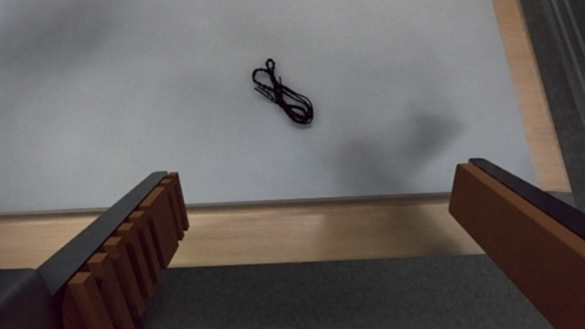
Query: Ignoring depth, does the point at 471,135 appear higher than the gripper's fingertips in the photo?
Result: yes
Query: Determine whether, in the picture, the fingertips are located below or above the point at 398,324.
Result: above
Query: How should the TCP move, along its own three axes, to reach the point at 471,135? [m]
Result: right 0.145 meters, down 0.038 meters, forward 0.172 meters
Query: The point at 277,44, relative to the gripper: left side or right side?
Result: left
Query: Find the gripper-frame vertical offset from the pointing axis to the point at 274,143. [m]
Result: down 0.045 meters
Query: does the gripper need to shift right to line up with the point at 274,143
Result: no
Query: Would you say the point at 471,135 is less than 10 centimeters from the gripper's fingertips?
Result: no
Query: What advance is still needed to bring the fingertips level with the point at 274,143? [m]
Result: ~0.174 meters
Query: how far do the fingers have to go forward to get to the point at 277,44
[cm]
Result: ~23.2 centimeters
